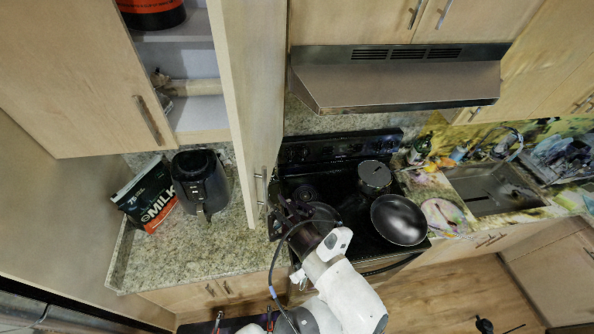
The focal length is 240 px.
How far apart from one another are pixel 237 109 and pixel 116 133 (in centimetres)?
66.3

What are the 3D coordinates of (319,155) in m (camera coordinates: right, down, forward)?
(0.134, -0.066, 1.419)

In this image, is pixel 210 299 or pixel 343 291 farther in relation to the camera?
pixel 210 299

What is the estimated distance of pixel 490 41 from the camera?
31.64 inches

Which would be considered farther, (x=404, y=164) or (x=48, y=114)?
(x=404, y=164)

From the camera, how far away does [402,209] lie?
1425 mm

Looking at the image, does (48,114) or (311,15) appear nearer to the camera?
(311,15)

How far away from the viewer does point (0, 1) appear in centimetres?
50.9

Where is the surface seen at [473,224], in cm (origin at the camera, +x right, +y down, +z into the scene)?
(107.1, 34.9, 146.4)

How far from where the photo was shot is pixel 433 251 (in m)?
1.75

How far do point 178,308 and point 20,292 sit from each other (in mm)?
1104

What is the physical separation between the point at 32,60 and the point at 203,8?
0.49 m

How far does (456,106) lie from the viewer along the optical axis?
0.81 metres

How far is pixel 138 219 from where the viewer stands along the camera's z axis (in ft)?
3.87

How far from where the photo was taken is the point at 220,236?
4.311ft

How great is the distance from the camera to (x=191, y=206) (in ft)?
4.17

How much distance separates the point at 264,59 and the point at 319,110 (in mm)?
263
